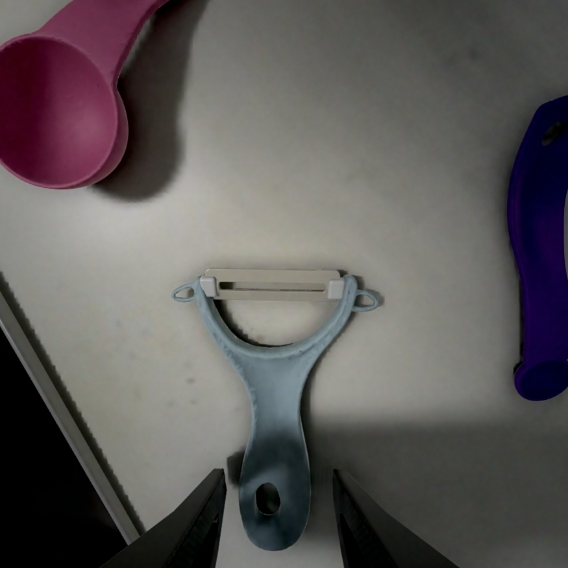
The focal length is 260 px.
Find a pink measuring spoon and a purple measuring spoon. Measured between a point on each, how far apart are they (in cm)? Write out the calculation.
Pink measuring spoon: at (61, 119), depth ≈ 8.8 cm
Purple measuring spoon: at (537, 222), depth ≈ 9.1 cm
Difference in the image plane ≈ 17.1 cm
Depth difference = 9.1 - 8.8 = 0.3 cm
Straight-line distance = sqrt(difference in the image plane^2 + depth difference^2) = sqrt(17.1^2 + 0.3^2) = 17.1 cm
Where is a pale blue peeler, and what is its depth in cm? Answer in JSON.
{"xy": [273, 446], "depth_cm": 10.6}
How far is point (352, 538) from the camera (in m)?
0.09
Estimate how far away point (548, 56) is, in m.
0.08
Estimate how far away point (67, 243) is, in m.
0.10
